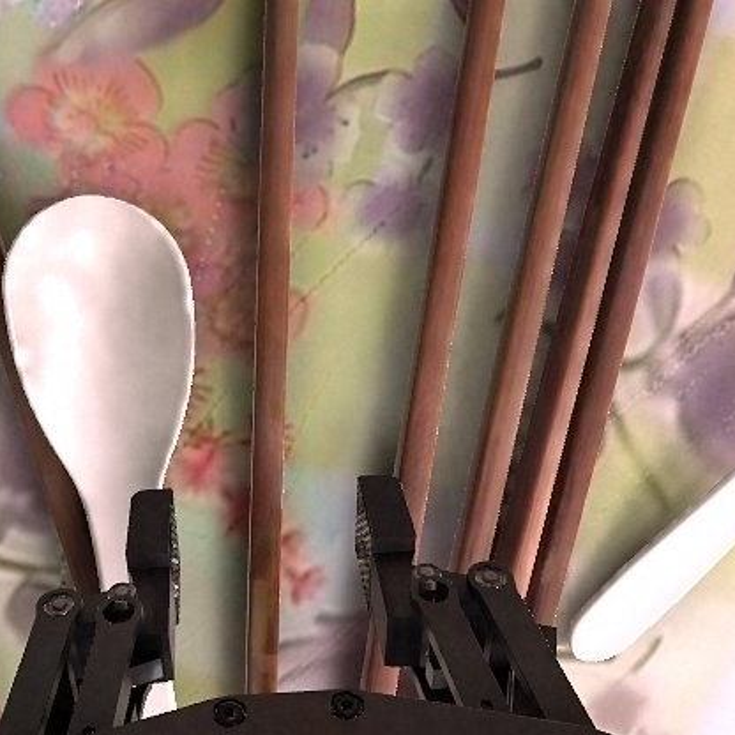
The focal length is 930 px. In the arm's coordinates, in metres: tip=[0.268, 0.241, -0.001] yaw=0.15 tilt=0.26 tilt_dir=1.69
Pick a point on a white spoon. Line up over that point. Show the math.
White spoon: at (117, 322)
Going straight down, the gripper lands at: (257, 465)
Error right in the picture ≈ -0.028 m
Error up in the picture ≈ 0.034 m
Picture right, in the arm's axes = (cos(yaw), sin(yaw)) = (cos(0.15), sin(0.15)) = (0.989, 0.149)
Picture up, in the arm's axes = (-sin(yaw), cos(yaw)) = (-0.149, 0.989)
Move = error right * picture right + error up * picture up = -0.028 * (0.989, 0.149) + 0.034 * (-0.149, 0.989) = (-0.033, 0.029) m
Goal = tip + move = (0.268, 0.241) + (-0.033, 0.029) = (0.235, 0.270) m
Distance to move = sqrt((-0.033)^2 + 0.029^2) = 0.044 m
Lined up before moving (within 0.02 m)? 0.044 >= 0.02, so no
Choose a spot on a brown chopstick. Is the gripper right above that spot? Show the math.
Brown chopstick: at (580, 36)
Going straight down, the gripper lands at: (257, 465)
Error right in the picture ≈ 0.068 m
Error up in the picture ≈ 0.086 m
Picture right, in the arm's axes = (cos(yaw), sin(yaw)) = (cos(0.15), sin(0.15)) = (0.989, 0.149)
Picture up, in the arm's axes = (-sin(yaw), cos(yaw)) = (-0.149, 0.989)
Move = error right * picture right + error up * picture up = 0.068 * (0.989, 0.149) + 0.086 * (-0.149, 0.989) = (0.054, 0.095) m
Goal = tip + move = (0.268, 0.241) + (0.054, 0.095) = (0.322, 0.336) m
Distance to move = sqrt(0.054^2 + 0.095^2) = 0.109 m
Lined up (within 0.02 m)? 0.109 >= 0.02, so no
